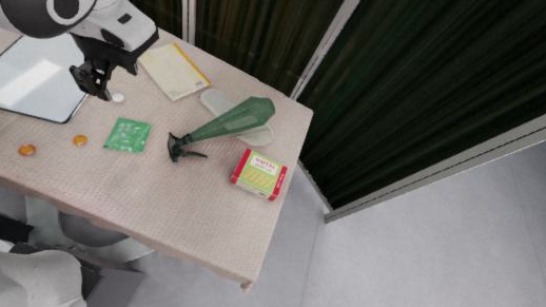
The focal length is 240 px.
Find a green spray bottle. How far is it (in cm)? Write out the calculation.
Location: (245, 120)
Endpoints: (209, 139), (272, 101)
Span in the image = √((272 − 209)² + (139 − 101)²) = 74 px
True span ≈ 22.7 cm
Distance = focal length × true span ÷ span in the image = 240 × 22.7 ÷ 74 = 73.6 cm
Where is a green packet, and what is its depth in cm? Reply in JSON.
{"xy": [119, 137], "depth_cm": 64.1}
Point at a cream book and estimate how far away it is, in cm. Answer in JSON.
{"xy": [176, 65], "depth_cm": 81.5}
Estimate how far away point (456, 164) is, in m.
0.780
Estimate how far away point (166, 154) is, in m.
0.668
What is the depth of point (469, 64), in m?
0.678
